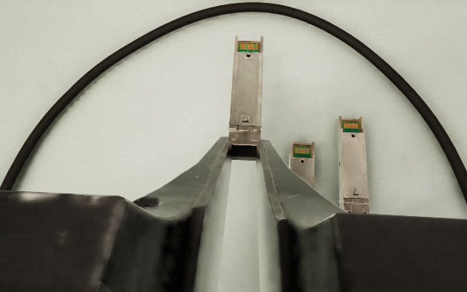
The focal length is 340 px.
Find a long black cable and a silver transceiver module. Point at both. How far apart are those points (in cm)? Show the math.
Long black cable: pixel (61, 104), depth ≈ 21.1 cm
Silver transceiver module: pixel (250, 55), depth ≈ 15.8 cm
Gap across the image ≈ 11.5 cm
Depth gap = 21.1 − 15.8 = 5.3 cm
Distance = √(gap across the image² + depth gap²) = √(11.5² + 5.3²) = 12.7 cm
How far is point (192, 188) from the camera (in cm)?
8.9
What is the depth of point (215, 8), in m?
0.221
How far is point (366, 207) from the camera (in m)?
0.182
